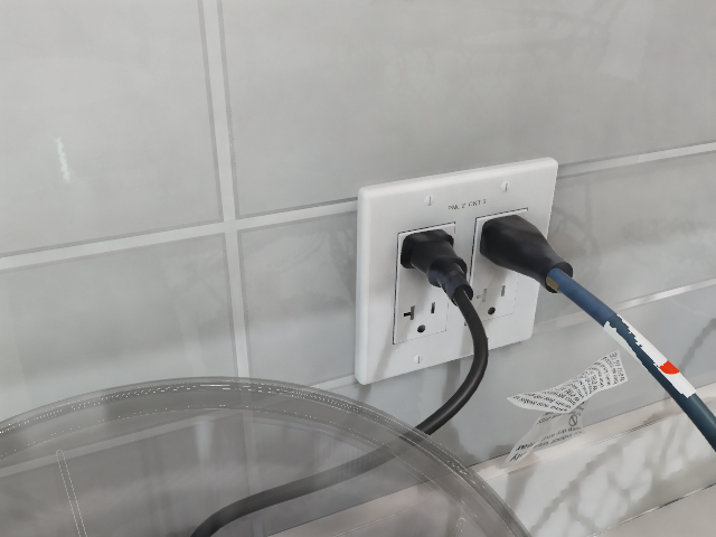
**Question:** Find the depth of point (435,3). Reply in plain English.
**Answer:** It's 29.2 centimetres away.

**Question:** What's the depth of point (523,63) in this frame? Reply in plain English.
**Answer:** 32.4 centimetres.

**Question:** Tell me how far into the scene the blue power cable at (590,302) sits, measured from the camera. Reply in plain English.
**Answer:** Approximately 29.9 centimetres.

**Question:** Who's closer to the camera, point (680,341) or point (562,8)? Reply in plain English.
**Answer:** Point (562,8), by the look of it.

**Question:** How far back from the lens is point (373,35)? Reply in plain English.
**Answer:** 28.6 centimetres.

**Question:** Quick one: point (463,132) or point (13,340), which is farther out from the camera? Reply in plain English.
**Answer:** That's point (463,132).

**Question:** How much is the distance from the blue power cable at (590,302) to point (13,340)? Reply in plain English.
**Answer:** Close to 25.1 centimetres.

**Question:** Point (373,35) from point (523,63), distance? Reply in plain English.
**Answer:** Estimated: 8.3 centimetres.

